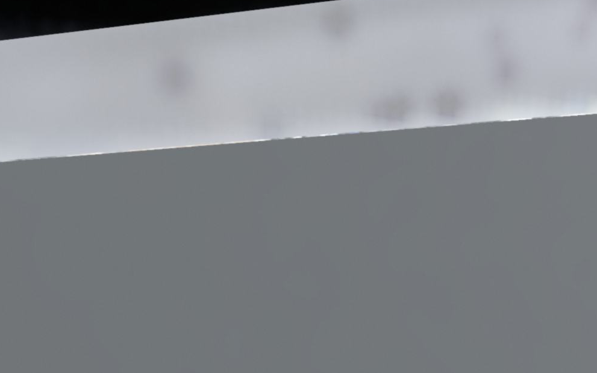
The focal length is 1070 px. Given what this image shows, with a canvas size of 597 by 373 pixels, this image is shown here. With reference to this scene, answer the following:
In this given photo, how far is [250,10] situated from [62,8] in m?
0.396

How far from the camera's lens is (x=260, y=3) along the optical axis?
229.1 cm

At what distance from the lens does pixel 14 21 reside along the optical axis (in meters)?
2.119

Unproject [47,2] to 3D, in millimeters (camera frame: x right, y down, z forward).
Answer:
(-500, -366, 2131)

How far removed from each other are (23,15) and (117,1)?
7.52 inches

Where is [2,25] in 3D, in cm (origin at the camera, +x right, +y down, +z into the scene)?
(-58.6, -31.8, 211.3)

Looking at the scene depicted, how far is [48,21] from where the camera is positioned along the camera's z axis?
2.143 meters

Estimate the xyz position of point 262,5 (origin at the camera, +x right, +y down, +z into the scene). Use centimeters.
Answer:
(-7.6, -38.9, 229.4)

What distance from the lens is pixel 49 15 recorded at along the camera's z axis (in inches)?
84.27

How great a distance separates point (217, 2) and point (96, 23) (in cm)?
26.1

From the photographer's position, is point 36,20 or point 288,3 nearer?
point 36,20

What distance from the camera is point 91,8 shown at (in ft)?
7.104

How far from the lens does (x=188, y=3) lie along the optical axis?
87.96 inches

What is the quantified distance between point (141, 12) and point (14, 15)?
0.255m

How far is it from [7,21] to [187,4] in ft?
1.203

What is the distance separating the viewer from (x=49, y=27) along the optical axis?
7.044ft

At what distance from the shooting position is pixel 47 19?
7.024 feet

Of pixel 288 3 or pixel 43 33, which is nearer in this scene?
pixel 43 33

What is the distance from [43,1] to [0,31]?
103mm

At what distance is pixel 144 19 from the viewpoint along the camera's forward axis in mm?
2211
